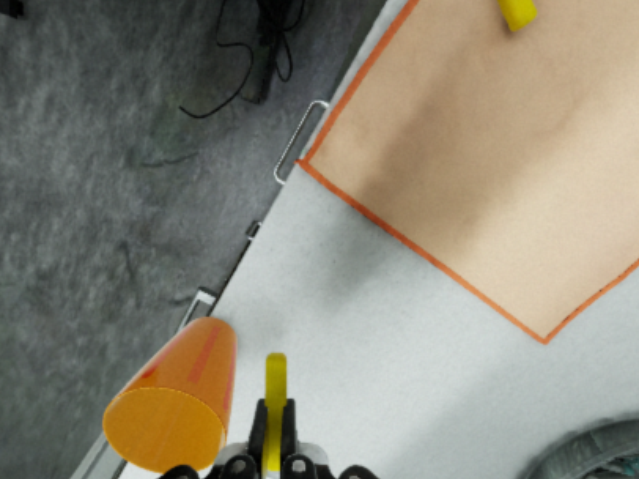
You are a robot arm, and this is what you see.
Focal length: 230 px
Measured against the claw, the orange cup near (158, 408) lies left.
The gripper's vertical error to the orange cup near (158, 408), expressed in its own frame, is 34 mm down.
